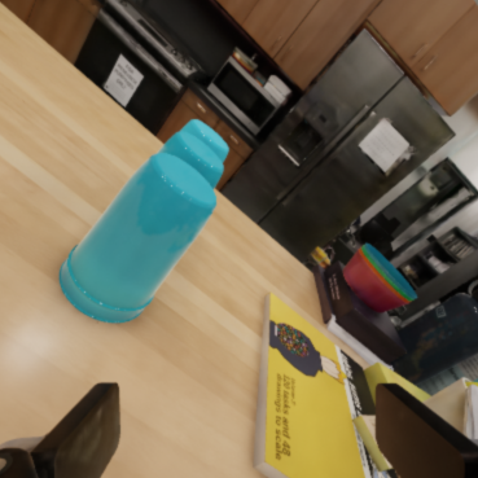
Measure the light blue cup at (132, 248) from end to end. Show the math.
Physical size ≈ 13.0 cm
Opposite edges: (82, 312), (196, 169)
Size in pixels = √((196 - 82)² + (312 - 169)²) = 183 px
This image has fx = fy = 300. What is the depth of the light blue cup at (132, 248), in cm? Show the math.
Depth = focal length × physical size / size in pixels = 300 × 13.0 / 183 = 21.3 cm
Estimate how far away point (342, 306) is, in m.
0.498
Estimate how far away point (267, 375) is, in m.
0.291
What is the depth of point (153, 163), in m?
0.184
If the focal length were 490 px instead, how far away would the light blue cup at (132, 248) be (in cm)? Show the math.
Depth = focal length × physical size / size in pixels = 490 × 13.0 / 183 = 34.8 cm
